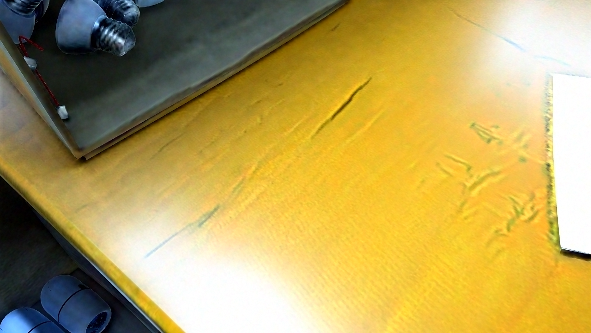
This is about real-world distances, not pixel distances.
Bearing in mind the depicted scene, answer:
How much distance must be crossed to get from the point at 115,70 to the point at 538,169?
1.044 ft

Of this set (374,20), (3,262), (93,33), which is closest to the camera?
(93,33)

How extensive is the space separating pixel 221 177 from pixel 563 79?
261 mm

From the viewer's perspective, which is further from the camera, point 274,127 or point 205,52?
point 205,52

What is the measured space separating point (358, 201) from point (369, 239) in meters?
0.03

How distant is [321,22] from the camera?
45.0cm

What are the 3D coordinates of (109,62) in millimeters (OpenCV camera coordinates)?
(-147, -82, 418)

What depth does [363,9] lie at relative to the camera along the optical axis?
0.46 m

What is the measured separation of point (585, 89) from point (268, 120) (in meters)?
0.23

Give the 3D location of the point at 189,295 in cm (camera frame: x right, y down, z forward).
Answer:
(-6.1, 7.5, 30.7)

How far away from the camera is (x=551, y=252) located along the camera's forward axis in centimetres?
31.6

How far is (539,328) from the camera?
0.948 ft

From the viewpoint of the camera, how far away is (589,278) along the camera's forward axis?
305mm

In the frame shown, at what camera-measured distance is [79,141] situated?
37.0cm

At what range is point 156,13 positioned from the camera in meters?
0.45

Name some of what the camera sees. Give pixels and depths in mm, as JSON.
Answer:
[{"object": "blue-grey bulb housing", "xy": [85, 22], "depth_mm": 395}]

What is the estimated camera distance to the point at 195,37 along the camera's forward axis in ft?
1.42
